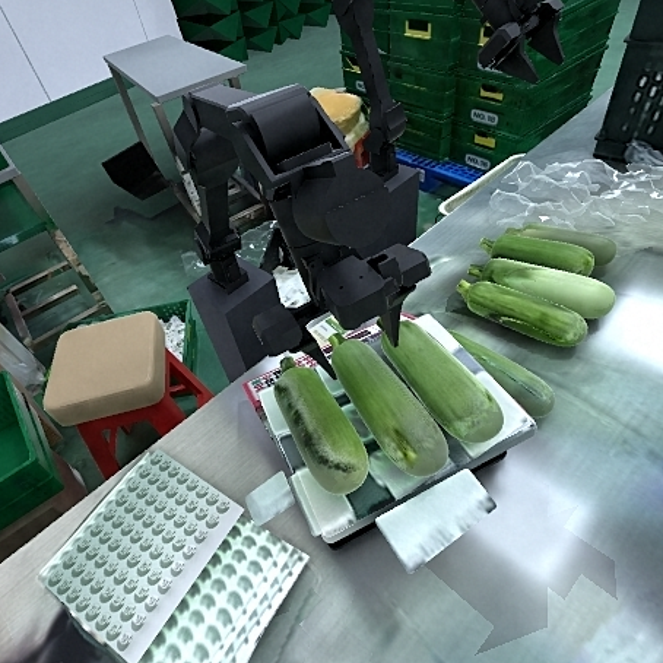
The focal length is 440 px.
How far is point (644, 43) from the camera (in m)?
0.859
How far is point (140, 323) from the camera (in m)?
1.289
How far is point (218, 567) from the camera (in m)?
0.566
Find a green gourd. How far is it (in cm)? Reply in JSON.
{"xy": [314, 421], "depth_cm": 49.3}
